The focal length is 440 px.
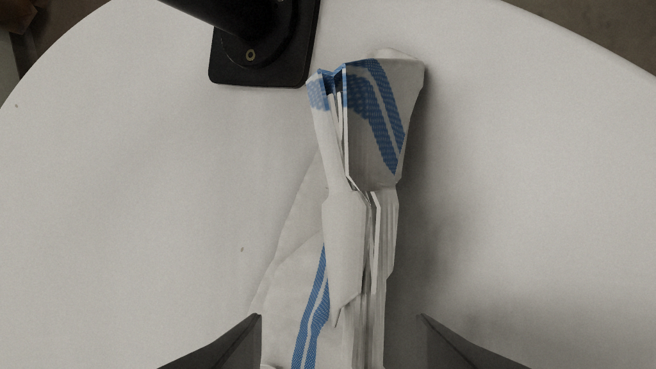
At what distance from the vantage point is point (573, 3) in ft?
2.637

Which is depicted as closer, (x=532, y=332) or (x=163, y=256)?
(x=532, y=332)

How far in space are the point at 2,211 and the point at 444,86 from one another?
0.452 metres

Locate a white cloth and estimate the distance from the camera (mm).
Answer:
(360,121), 151 mm

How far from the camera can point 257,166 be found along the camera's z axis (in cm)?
26.6

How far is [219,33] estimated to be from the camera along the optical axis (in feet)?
0.916

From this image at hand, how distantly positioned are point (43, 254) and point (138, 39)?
0.704ft

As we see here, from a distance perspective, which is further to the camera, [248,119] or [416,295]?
[248,119]

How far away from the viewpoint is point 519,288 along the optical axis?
0.612 feet

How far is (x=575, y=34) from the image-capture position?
0.589 feet

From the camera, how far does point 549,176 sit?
7.17 inches

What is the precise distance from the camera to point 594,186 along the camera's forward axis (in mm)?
173

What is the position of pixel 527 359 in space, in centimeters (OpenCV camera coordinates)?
(8.3, 7.3, 18.4)

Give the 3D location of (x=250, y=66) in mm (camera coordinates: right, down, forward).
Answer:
(-45, -69, 258)

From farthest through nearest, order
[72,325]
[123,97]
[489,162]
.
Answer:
1. [72,325]
2. [123,97]
3. [489,162]

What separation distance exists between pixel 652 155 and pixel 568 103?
0.116ft

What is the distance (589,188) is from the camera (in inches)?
6.87

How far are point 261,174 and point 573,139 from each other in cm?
16.3
